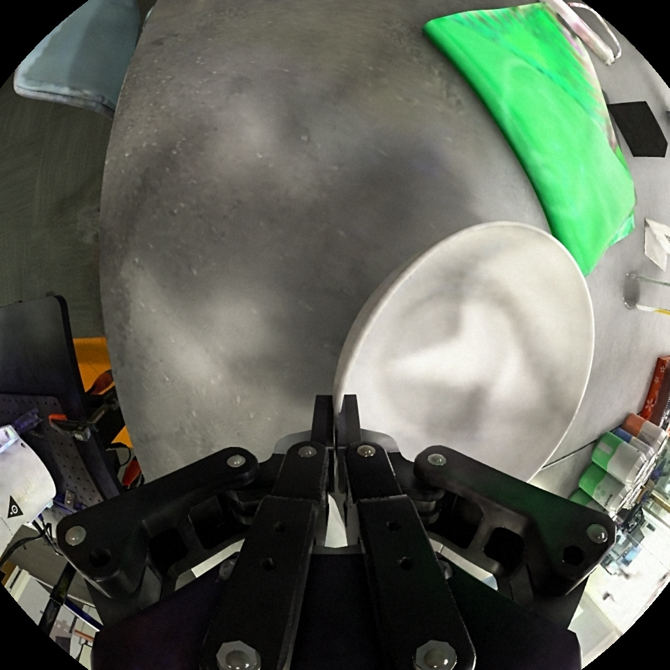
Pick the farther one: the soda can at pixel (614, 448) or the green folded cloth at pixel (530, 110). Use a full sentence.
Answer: Between the soda can at pixel (614, 448) and the green folded cloth at pixel (530, 110), the object deeper in the scene is the soda can.
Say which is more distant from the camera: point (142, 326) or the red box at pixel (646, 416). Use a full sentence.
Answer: In this photo, of point (142, 326) and the red box at pixel (646, 416), the more distant one is the red box at pixel (646, 416).
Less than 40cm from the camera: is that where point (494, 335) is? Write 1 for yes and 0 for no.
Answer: 1
